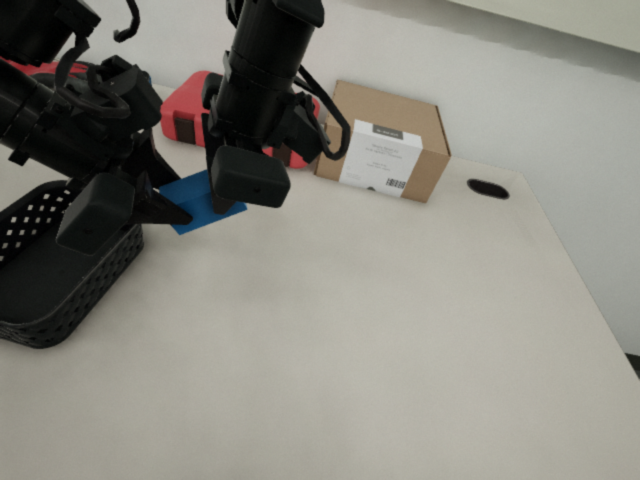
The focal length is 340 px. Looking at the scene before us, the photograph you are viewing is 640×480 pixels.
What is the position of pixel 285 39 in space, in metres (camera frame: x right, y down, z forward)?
(-0.026, -0.151, 0.256)

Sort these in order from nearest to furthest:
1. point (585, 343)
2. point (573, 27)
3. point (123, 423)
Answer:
1. point (123, 423)
2. point (585, 343)
3. point (573, 27)

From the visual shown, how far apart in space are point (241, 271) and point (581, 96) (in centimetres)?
80.1

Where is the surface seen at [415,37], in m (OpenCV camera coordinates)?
(0.193, -0.409, 0.688)

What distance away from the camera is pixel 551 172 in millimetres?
863

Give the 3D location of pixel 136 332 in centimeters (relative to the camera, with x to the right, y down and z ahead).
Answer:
(-20.8, 10.5, 38.7)

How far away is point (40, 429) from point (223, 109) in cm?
33.1

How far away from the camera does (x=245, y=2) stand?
0.254m

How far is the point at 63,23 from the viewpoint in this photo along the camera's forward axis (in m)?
0.240

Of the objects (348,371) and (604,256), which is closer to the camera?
(348,371)

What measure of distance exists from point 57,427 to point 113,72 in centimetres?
32.2

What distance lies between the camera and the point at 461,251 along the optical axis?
600 millimetres

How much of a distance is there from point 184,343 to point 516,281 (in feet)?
1.713

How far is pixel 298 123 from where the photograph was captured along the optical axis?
31.5 cm

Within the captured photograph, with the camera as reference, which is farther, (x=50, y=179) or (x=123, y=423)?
(x=50, y=179)

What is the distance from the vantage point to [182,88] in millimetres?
671

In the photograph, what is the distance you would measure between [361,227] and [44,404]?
0.463 m

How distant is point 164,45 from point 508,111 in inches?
30.67

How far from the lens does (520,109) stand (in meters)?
0.764

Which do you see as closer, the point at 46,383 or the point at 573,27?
the point at 46,383

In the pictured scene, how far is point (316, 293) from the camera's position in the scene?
0.475 m

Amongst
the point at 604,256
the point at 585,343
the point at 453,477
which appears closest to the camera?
the point at 453,477

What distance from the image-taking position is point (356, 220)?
602 millimetres
